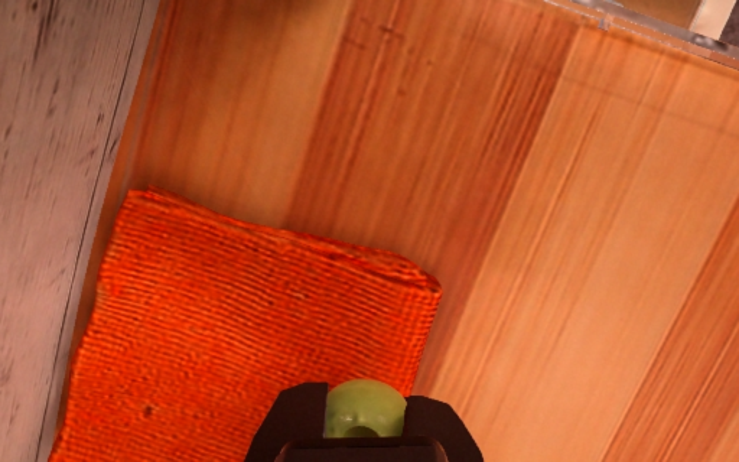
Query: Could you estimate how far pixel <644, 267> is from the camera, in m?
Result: 0.216 m
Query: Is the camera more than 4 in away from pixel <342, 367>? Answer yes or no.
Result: Yes
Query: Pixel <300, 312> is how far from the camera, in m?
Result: 0.216 m
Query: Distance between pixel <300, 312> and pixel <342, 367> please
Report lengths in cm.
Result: 2.1 cm
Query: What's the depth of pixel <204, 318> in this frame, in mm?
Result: 220 mm
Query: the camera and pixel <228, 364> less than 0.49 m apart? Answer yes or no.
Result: Yes
